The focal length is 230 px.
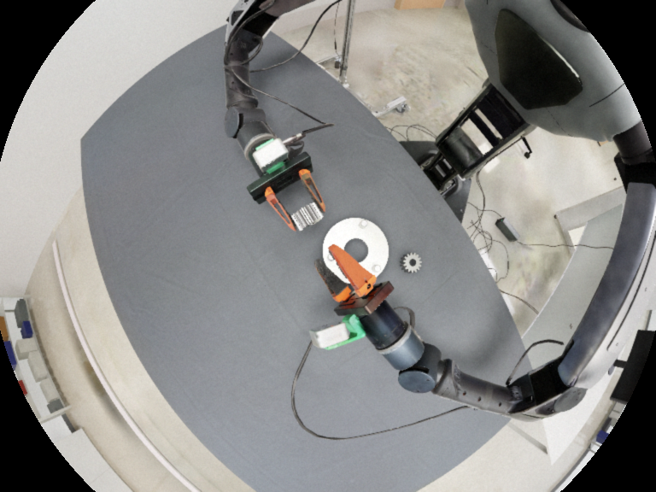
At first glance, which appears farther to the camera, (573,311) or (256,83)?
(573,311)

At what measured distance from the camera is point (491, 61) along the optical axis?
0.27 m

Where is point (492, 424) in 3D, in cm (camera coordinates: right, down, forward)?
(49.0, 53.1, 42.5)

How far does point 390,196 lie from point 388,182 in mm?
35

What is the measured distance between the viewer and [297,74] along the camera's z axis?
54.2cm

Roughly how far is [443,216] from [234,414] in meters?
0.69

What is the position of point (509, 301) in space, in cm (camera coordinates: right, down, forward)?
(137.9, 42.5, 136.2)

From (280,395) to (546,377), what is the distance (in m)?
0.53

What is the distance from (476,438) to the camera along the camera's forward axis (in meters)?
0.42

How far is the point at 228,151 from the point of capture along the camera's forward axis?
0.51 meters

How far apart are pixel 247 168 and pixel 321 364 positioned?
466 mm

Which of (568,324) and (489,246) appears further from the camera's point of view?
(489,246)

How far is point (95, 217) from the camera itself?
1.563ft

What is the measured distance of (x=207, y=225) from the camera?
0.48 meters

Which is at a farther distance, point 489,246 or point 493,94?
point 489,246

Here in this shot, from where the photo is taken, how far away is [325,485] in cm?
39.8

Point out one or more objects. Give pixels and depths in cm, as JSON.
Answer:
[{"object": "charger", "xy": [503, 221], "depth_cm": 133.9}]

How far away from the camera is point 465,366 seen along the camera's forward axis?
1.481 feet
